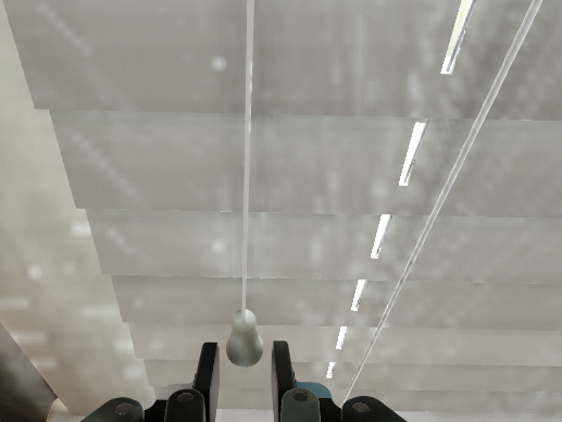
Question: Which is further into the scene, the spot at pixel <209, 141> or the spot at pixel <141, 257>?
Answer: Looks like the spot at pixel <141, 257>.

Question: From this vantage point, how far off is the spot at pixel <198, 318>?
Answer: It's about 22.2 centimetres away.

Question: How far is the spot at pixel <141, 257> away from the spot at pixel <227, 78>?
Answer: Estimated: 9.5 centimetres.

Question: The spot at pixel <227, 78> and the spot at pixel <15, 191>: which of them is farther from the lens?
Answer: the spot at pixel <15, 191>

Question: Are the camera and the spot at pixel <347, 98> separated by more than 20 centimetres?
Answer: no

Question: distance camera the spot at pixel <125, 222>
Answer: 17.1 centimetres.

